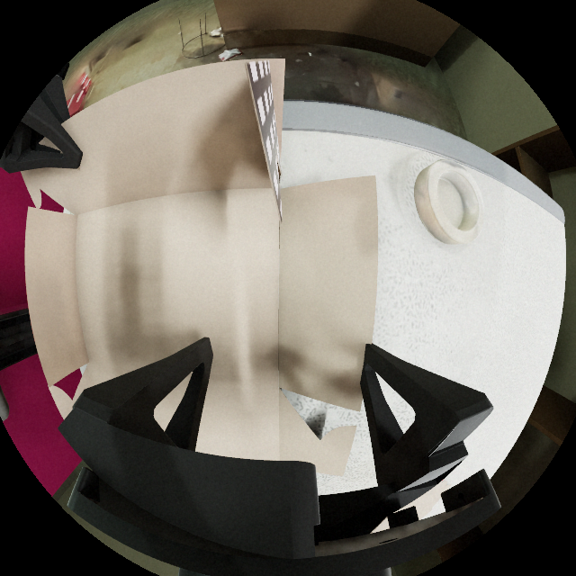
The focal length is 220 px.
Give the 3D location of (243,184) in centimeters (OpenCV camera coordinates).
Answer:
(-2.7, -6.3, 12.1)

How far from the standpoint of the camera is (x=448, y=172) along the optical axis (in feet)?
0.365

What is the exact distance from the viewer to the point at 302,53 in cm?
81.0

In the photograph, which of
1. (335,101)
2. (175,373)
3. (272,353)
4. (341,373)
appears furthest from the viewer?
(335,101)

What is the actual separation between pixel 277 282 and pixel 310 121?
11.4 centimetres

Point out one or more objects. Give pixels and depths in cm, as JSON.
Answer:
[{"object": "short hollow cylinder", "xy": [456, 204], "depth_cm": 12.6}]

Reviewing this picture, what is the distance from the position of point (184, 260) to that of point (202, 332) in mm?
48

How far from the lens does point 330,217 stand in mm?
109

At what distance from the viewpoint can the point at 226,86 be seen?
66mm

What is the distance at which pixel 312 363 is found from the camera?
123 millimetres

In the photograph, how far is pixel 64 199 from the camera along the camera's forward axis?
0.330 ft

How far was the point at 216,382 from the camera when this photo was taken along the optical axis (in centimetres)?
13.7

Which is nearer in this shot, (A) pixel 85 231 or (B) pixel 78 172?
(B) pixel 78 172

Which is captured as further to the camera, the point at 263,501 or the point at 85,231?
the point at 85,231

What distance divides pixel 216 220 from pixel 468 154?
0.732 ft

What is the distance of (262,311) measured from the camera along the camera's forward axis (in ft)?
0.435

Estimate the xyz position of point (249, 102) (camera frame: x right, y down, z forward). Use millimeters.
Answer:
(-18, -86, 74)

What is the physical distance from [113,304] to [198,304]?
74mm
